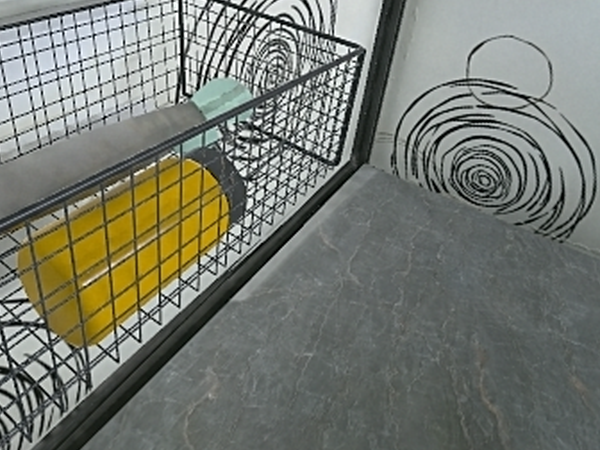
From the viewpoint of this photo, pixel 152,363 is 23 inches away.
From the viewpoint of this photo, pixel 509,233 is 32 inches away.
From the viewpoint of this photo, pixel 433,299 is 27 inches away.
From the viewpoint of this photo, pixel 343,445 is 21 inches away.
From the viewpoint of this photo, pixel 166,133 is 9 inches away.
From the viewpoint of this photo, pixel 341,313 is 26 inches away.
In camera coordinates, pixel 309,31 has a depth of 12 inches.
